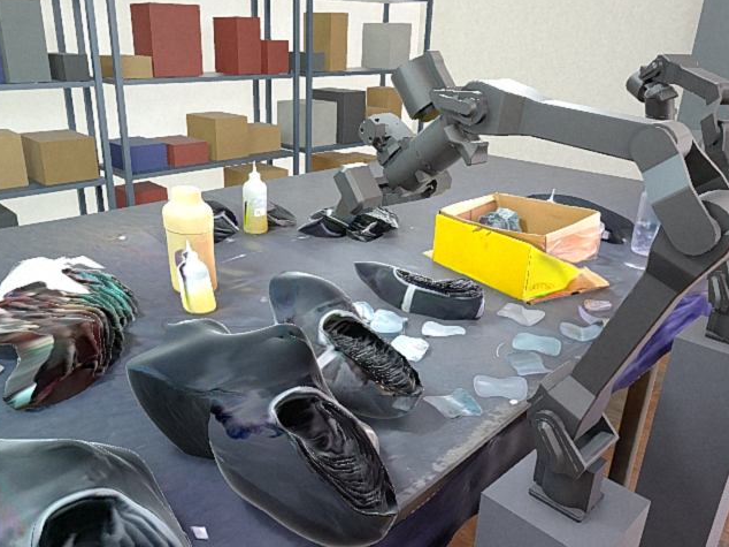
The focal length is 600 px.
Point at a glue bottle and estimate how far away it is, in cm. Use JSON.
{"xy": [251, 215], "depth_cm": 160.5}
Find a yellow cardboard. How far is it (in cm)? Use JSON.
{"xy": [492, 259], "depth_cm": 124.8}
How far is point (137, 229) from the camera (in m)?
1.657
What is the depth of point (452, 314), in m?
1.129
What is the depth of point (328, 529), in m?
0.594
